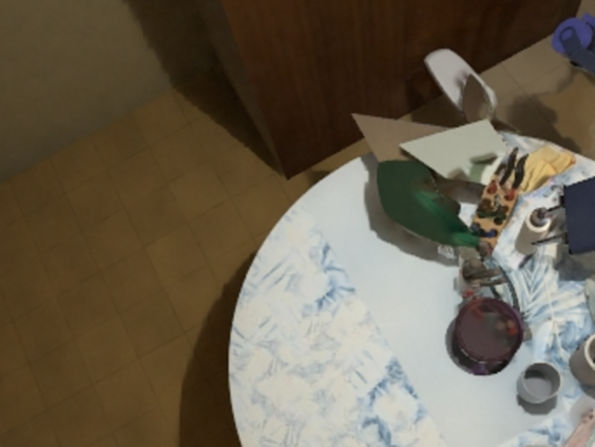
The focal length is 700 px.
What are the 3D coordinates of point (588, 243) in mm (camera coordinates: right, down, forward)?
(601, 42, 1490)

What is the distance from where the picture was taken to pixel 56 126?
2.752m

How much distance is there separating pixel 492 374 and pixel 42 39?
1780mm

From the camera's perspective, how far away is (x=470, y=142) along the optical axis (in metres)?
1.683

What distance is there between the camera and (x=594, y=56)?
4.849ft

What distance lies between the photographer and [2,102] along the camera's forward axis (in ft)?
8.197

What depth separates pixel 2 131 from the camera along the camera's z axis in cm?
262.4

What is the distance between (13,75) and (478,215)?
1.671 metres

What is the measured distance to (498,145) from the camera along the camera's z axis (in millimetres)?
1673

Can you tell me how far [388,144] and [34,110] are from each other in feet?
4.969

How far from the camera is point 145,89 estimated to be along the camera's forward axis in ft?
9.307

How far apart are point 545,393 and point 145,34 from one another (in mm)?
1828

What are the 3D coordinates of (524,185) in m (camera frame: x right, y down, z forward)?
(0.554, -0.092, 1.762)

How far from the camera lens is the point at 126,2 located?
2405 mm

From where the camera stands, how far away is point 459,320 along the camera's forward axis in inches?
63.62

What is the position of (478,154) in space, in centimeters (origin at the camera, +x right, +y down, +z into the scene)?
(42.0, -16.0, 166.7)
